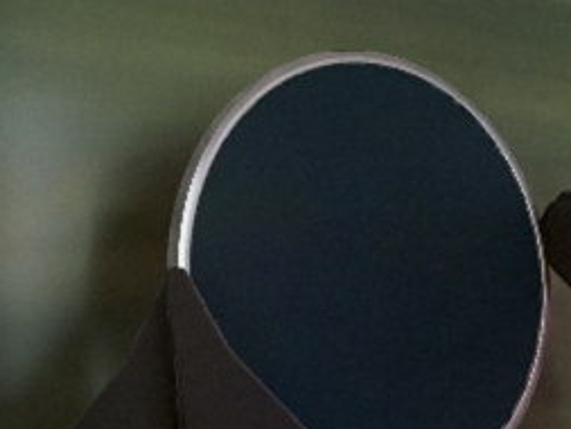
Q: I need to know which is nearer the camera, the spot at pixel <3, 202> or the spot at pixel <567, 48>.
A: spot at pixel <3, 202>
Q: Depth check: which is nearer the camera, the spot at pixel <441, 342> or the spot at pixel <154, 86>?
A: spot at pixel <441, 342>
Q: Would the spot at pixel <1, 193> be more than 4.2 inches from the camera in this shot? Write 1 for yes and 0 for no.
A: 1
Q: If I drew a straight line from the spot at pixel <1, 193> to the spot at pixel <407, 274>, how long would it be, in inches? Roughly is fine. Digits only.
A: 5
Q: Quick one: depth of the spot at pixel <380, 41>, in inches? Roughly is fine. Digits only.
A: 10
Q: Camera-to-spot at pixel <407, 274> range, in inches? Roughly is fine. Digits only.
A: 6
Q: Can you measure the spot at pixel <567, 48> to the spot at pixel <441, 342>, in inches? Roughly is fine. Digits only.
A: 9
